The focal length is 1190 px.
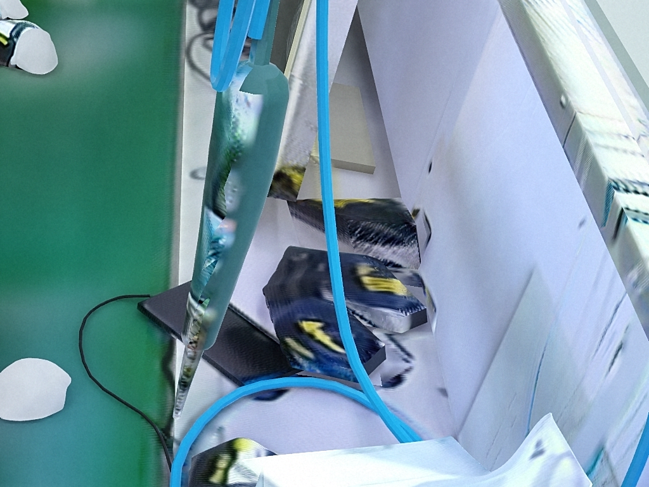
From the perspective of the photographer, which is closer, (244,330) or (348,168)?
(244,330)

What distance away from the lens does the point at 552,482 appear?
61.3 centimetres

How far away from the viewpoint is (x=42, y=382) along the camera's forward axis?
1039 mm

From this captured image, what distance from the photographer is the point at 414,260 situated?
4.404 feet

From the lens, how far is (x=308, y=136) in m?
1.227

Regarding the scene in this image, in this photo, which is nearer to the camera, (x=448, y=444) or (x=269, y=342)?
(x=448, y=444)

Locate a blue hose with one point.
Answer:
[176, 474]

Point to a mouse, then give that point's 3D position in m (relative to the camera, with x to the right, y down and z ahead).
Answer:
[27, 45], at (-0.369, -0.245, 1.481)

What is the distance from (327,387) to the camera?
1.146 m

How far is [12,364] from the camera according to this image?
1.046m

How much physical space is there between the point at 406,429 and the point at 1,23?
0.767m

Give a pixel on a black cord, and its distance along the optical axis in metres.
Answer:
(125, 403), 1.072 metres

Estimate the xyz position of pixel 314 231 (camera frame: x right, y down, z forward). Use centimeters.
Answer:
(-1.1, -1.4, 130.9)

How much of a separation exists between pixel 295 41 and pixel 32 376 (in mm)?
411

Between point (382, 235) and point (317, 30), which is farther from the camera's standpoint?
point (382, 235)

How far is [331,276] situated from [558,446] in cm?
31.1

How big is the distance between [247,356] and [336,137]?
453 millimetres

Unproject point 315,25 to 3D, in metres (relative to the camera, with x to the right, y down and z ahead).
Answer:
(-0.009, -0.211, 1.150)

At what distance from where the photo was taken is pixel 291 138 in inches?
48.31

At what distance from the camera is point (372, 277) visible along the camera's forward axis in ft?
4.147
